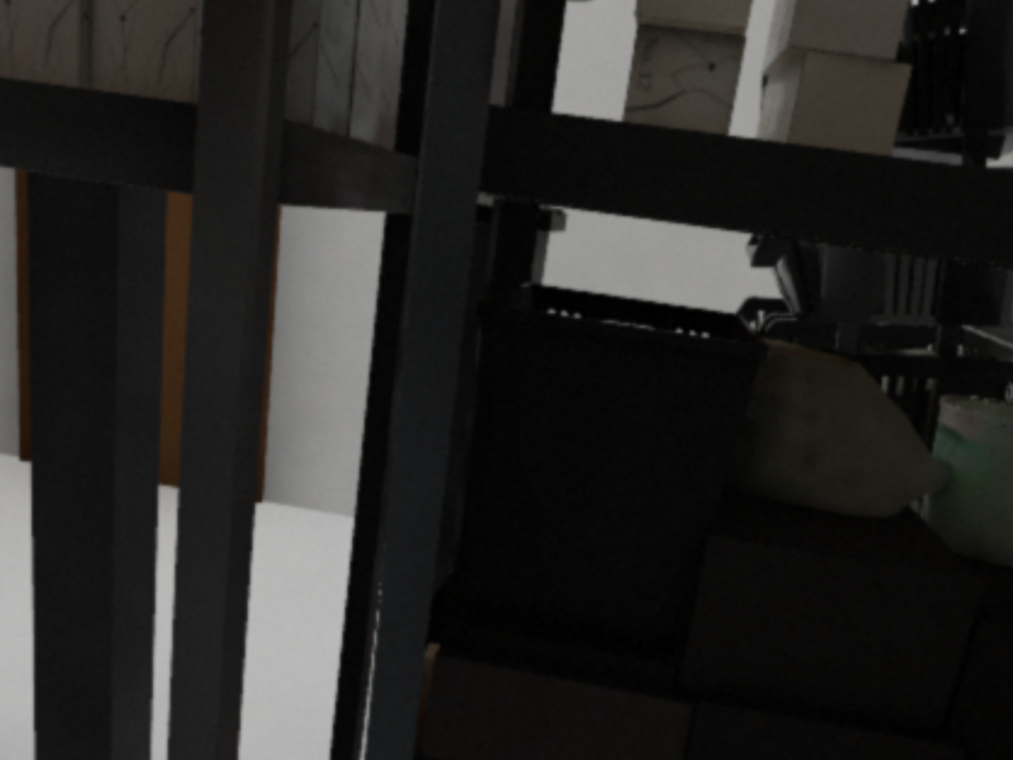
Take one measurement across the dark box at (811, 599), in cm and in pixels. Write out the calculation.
Physical size ≈ 18.9 cm
Edge pixels: (694, 579), (971, 628)
Size in the image = √((971 - 694)² + (628 - 579)²) = 281 px
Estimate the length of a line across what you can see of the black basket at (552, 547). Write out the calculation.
Physical size ≈ 17.3 cm
Edge pixels: (476, 448), (723, 486)
Size in the image = √((723 - 476)² + (486 - 448)²) = 250 px
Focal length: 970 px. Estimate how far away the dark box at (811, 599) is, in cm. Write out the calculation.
Distance = focal length × physical size / size in the image = 970 × 18.9 / 281 = 65.2 cm
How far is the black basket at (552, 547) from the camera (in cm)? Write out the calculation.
Distance = focal length × physical size / size in the image = 970 × 17.3 / 250 = 67.1 cm
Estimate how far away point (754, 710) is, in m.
0.68
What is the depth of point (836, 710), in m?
0.69
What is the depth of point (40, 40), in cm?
68.0
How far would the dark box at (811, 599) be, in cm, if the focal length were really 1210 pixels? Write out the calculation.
Distance = focal length × physical size / size in the image = 1210 × 18.9 / 281 = 81.4 cm
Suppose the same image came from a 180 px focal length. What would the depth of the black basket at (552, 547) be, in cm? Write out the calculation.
Distance = focal length × physical size / size in the image = 180 × 17.3 / 250 = 12.5 cm
